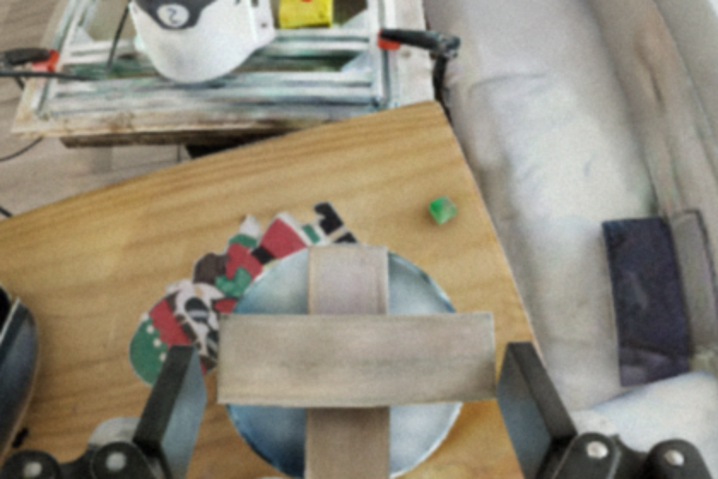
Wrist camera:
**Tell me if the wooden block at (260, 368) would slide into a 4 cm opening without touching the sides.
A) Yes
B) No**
A

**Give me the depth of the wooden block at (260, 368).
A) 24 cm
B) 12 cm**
B

